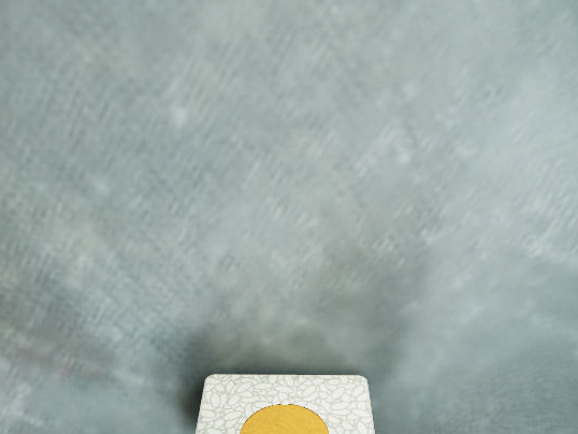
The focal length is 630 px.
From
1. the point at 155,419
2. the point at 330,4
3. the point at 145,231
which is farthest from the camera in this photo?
the point at 155,419

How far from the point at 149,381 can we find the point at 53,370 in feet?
0.07

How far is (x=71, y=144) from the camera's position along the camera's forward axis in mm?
118

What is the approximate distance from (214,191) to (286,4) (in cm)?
3.8

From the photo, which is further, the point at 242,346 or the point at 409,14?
the point at 242,346

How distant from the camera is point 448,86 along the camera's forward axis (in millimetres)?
112

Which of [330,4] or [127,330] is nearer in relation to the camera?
[330,4]

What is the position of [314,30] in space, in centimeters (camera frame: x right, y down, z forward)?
(0.4, -3.2, 10.8)

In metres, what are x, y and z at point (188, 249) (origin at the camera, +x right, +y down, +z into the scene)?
(-0.021, 0.007, 0.129)

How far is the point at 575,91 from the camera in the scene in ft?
0.37

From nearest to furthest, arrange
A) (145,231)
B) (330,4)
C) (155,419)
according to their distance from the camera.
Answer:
1. (330,4)
2. (145,231)
3. (155,419)

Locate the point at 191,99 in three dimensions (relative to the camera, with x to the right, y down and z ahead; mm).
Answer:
(-18, -21, 114)

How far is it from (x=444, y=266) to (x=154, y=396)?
0.243 feet

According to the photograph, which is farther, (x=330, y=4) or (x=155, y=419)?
(x=155, y=419)

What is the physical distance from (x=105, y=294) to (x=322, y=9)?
2.93 inches

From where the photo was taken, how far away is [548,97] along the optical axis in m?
0.11

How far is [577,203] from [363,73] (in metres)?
0.05

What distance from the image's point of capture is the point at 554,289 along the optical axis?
0.436 ft

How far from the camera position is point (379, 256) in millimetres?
129

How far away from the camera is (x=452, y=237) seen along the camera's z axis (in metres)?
0.13

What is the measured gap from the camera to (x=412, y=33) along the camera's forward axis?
0.11m

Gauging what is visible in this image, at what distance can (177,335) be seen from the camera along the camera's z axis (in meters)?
0.14

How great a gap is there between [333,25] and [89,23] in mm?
42
